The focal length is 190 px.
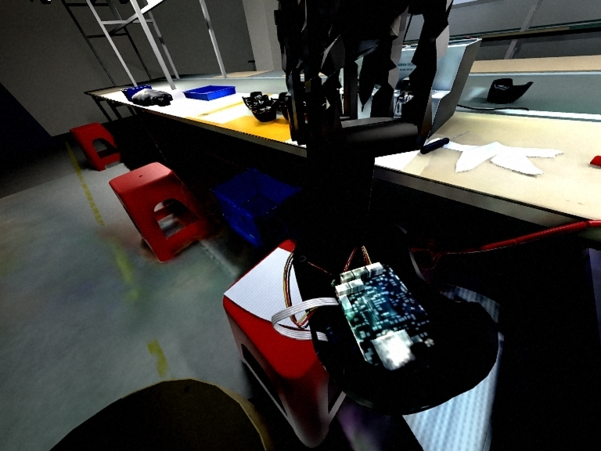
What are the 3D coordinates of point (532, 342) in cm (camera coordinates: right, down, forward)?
(32.6, 16.5, 27.4)

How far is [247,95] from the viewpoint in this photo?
109.7 centimetres

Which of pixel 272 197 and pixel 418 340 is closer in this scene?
pixel 418 340

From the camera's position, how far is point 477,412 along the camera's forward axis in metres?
0.27

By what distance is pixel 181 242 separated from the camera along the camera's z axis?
4.172ft

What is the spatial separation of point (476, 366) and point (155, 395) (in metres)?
0.67

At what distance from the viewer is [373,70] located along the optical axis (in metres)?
0.40

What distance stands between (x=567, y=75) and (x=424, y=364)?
126.7 centimetres

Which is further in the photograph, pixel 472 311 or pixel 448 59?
pixel 448 59

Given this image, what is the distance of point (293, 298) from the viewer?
48.5 cm

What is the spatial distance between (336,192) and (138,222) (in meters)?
1.37

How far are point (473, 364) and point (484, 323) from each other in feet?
0.05

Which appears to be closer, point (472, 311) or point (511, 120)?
point (472, 311)

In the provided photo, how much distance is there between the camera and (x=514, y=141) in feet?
1.26

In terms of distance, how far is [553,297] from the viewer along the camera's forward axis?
278 millimetres

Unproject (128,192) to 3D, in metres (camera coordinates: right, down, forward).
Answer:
(-0.899, -0.174, 1.020)

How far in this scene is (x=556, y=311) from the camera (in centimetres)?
26.2
